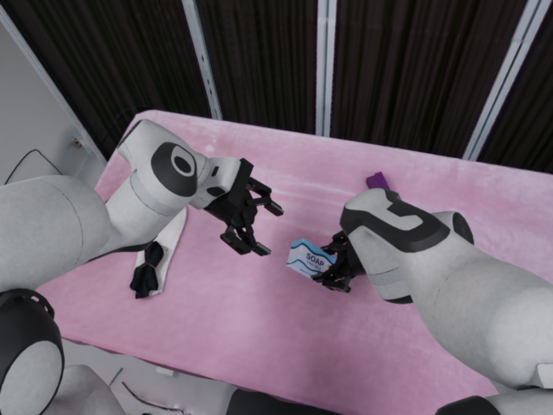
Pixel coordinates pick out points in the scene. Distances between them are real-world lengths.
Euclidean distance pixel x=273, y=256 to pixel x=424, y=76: 86 cm
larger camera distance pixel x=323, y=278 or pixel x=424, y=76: pixel x=424, y=76
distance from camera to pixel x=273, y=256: 119 cm
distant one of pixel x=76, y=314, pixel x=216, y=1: pixel x=216, y=1
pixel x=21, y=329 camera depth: 39 cm
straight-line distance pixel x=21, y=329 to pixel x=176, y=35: 161 cm
